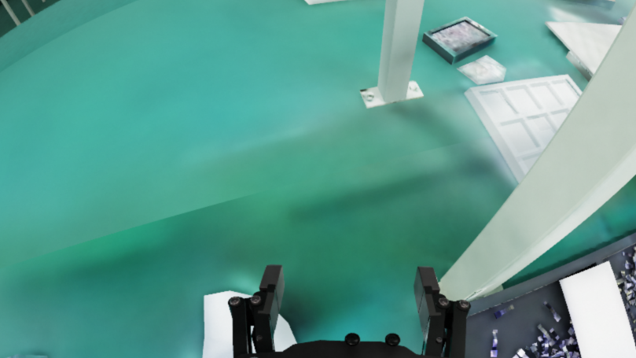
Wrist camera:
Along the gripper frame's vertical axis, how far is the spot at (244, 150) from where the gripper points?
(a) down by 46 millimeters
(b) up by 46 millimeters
(a)
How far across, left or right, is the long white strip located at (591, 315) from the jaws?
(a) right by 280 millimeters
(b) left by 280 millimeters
(a)
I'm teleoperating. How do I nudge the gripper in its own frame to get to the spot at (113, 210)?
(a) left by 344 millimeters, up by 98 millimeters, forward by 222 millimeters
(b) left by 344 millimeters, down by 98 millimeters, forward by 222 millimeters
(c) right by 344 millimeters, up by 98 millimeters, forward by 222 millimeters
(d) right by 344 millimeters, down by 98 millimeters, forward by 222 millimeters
(b)
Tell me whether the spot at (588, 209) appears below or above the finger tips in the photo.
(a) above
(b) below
(a)
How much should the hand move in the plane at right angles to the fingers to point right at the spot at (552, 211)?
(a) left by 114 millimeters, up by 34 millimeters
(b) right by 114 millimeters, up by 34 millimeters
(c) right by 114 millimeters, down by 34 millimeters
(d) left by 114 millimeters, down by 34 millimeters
(b)
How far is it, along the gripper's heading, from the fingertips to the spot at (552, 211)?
10 millimeters
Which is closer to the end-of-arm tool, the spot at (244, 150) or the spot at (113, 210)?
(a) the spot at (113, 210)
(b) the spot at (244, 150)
(b)
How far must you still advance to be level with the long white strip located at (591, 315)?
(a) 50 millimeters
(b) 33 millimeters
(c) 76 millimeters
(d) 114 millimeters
(c)
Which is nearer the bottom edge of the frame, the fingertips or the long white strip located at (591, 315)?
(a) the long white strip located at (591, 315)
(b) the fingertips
(a)
